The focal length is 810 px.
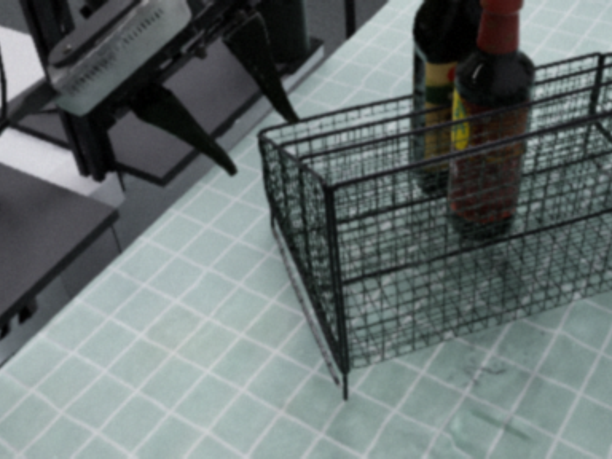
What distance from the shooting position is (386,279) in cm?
75.7

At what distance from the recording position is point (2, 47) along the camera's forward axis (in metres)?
1.099

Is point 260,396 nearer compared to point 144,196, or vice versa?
point 260,396

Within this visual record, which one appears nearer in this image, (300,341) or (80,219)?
(300,341)

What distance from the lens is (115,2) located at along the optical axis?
42.2 centimetres

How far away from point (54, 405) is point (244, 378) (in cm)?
16.1

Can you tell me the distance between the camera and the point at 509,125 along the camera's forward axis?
63.4cm

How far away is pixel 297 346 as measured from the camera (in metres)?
0.708

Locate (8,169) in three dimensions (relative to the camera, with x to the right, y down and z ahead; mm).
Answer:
(-324, -65, 889)

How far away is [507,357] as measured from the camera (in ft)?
2.235

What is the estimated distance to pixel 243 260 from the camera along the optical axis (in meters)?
0.792

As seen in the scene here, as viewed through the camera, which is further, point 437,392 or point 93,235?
point 93,235

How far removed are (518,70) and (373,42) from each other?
0.475 m

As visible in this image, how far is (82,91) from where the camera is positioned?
42.0 centimetres

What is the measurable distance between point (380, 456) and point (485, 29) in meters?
0.334

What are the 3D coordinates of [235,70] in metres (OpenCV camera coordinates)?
(-0.086, -0.193, 0.990)

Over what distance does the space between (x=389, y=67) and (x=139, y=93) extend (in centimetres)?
57.0

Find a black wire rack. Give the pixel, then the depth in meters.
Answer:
[343,341], 0.605 meters
